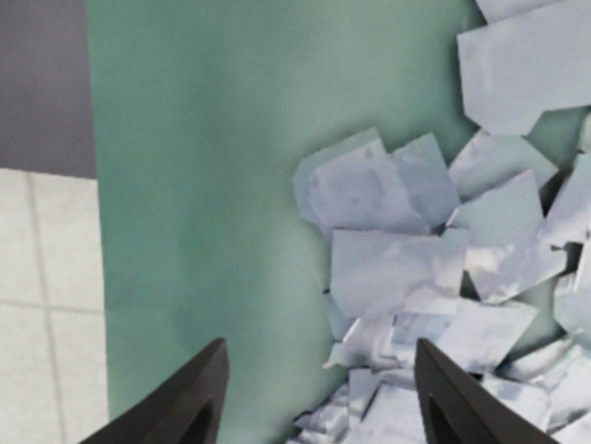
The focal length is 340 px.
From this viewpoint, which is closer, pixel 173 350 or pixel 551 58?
pixel 551 58

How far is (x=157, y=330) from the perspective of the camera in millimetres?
160

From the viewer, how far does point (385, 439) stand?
6.34 inches

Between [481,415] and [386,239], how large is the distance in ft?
0.22

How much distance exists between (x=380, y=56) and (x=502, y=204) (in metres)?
0.07

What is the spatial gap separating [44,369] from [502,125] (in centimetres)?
149.4

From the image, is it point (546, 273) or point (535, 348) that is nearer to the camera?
point (546, 273)

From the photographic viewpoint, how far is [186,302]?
0.500 feet

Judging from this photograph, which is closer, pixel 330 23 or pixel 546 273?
pixel 330 23

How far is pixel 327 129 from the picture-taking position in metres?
0.12

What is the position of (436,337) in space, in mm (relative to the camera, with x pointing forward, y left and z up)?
(145, -61, -48)

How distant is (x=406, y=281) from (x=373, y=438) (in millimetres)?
80

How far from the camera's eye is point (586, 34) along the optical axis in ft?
0.31

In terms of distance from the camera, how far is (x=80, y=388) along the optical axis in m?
1.25

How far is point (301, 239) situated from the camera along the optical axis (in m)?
0.14

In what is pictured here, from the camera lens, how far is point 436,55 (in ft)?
0.34

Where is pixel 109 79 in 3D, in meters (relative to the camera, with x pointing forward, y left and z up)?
(0.115, 0.062, 0.049)

